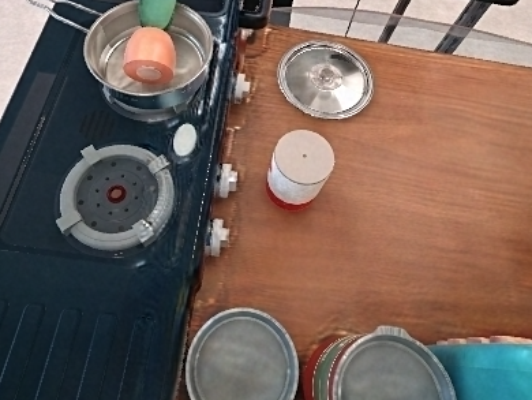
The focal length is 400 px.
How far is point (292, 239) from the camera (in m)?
0.33
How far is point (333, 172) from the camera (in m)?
0.36
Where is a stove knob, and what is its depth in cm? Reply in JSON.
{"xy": [218, 242], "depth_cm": 29.2}
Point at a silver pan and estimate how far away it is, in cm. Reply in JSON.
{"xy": [104, 66], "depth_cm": 32.7}
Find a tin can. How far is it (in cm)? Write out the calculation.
Pixel: (225, 361)
Opposite edges: (186, 360), (297, 360)
Span in the image = 297 − 186 = 111 px
Actual span ≈ 6.6 cm
Distance from the camera = focal length × actual span ÷ span in the image = 400 × 6.6 ÷ 111 = 23.8 cm
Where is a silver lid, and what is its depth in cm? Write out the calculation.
Pixel: (341, 86)
Opposite edges: (279, 64), (372, 95)
Span in the image = √((372 − 279)² + (95 − 64)²) = 98 px
Actual span ≈ 9.8 cm
Distance from the camera = focal length × actual span ÷ span in the image = 400 × 9.8 ÷ 98 = 40.0 cm
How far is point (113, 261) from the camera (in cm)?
26.9
